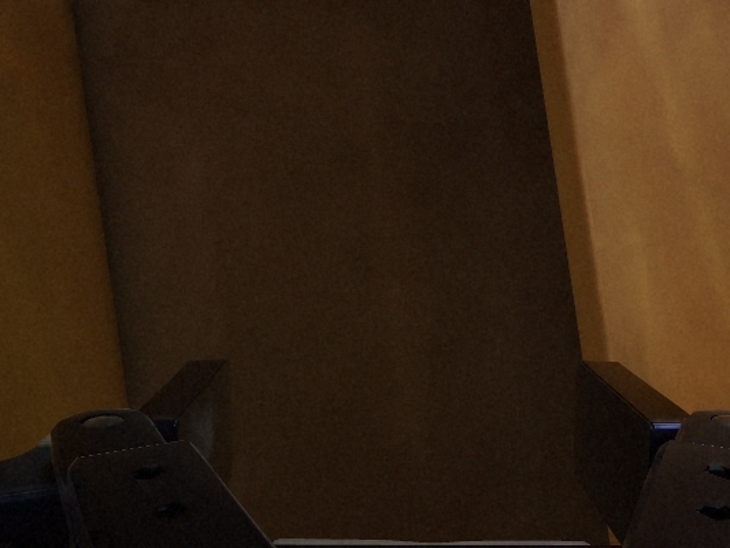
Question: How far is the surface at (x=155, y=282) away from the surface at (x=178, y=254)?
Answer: About 1.8 centimetres

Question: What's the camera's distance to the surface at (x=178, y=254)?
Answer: About 39.3 centimetres

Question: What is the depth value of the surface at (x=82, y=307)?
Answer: About 35.0 centimetres

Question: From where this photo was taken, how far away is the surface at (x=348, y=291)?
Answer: About 39.2 centimetres

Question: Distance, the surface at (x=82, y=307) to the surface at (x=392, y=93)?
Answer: About 17.9 centimetres

